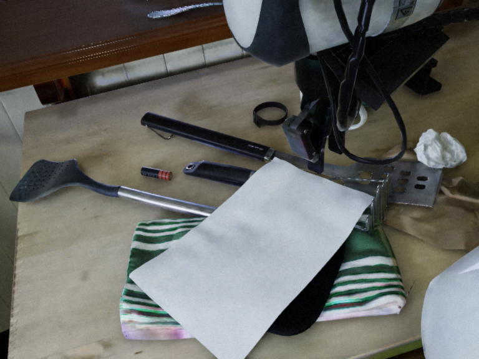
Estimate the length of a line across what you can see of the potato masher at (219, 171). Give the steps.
True span ≈ 2.7 cm
Edge pixels: (217, 181), (221, 164)
Span in pixels = sqrt((221 - 217)^2 + (181 - 164)^2) = 17 px
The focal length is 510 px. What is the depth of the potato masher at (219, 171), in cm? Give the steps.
Distance = focal length * true span / span in pixels = 510 * 2.7 / 17 = 81.0 cm
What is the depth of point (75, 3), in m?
0.93
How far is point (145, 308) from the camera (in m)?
0.59
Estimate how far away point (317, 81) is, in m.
0.55
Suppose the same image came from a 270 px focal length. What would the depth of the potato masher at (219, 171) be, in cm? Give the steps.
Distance = focal length * true span / span in pixels = 270 * 2.7 / 17 = 42.9 cm
